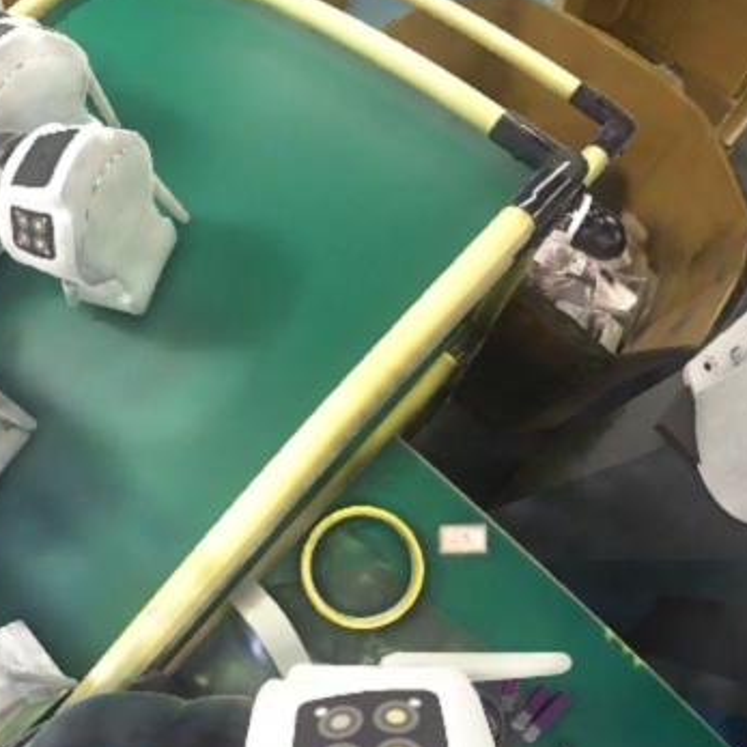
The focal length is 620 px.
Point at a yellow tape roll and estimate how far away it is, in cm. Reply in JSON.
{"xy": [336, 618], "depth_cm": 43.2}
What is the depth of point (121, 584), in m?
0.428
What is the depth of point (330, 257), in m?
0.456
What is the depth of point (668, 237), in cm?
92.4
